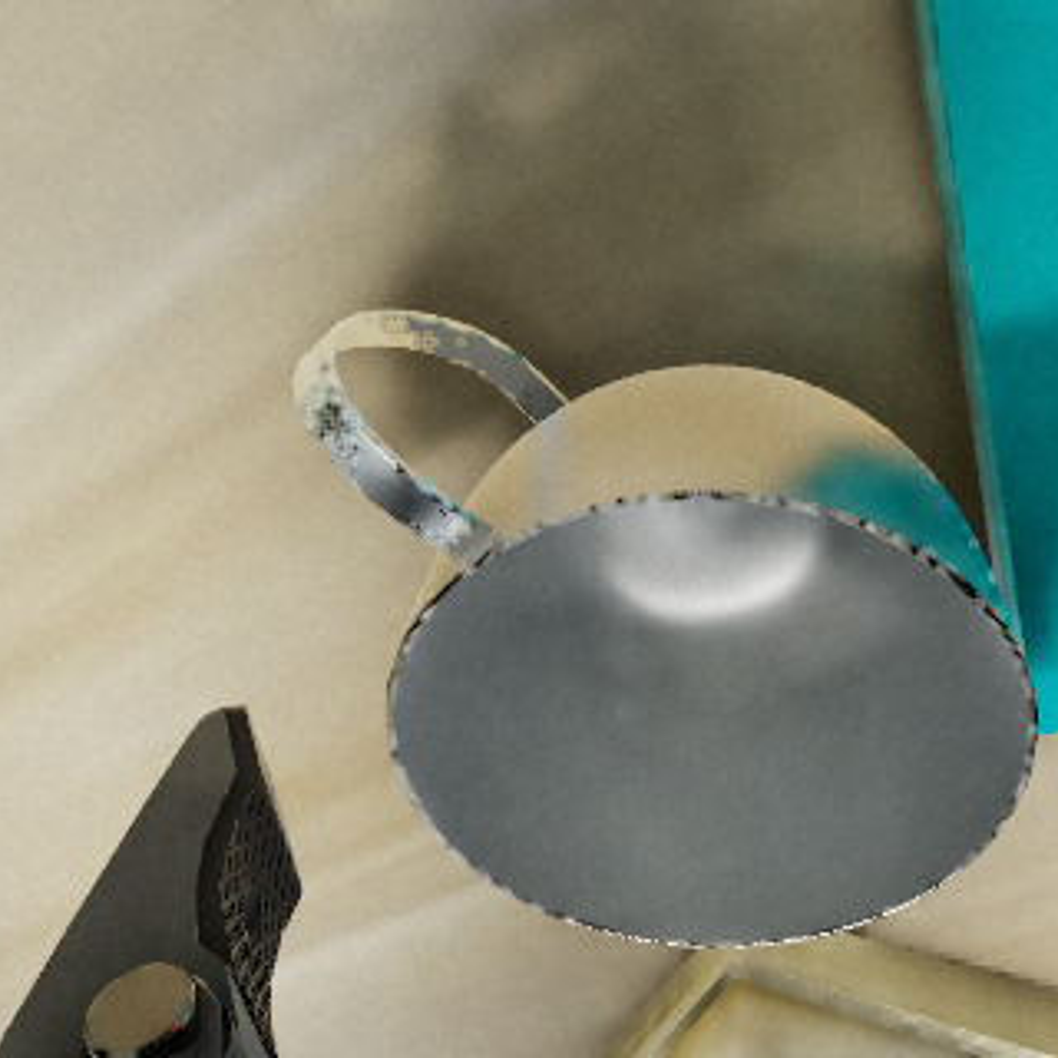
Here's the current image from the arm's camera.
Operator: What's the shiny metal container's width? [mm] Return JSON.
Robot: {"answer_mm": 73}
